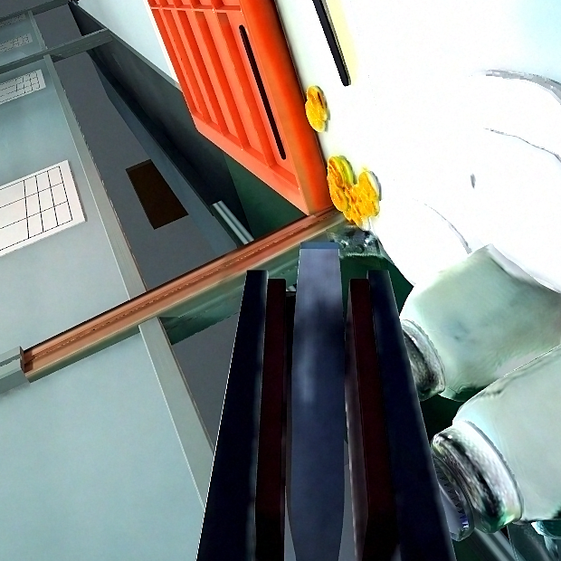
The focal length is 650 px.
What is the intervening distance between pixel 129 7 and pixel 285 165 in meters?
0.95

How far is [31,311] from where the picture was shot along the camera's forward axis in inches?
27.60

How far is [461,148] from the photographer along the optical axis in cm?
36.1

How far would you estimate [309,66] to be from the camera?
21.82 inches

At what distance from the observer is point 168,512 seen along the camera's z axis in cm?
42.2

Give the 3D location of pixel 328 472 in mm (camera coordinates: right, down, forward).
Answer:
(10, 42, 142)

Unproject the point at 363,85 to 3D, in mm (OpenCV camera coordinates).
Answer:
(60, -141, 467)

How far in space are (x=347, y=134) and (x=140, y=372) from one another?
0.26 metres

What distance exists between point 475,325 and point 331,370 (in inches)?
9.35

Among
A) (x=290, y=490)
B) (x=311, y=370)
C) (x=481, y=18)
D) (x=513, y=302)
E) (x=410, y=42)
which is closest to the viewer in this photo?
(x=311, y=370)

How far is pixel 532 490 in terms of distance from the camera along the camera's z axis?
0.821 feet

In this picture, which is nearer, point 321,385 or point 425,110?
point 321,385

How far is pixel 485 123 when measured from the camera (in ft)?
1.08

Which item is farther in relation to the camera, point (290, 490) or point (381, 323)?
point (290, 490)

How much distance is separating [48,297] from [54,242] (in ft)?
0.47

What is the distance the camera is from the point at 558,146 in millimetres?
283

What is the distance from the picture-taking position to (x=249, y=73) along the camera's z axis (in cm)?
66.7

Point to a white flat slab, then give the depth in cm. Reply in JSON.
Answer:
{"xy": [544, 248], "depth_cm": 32.3}
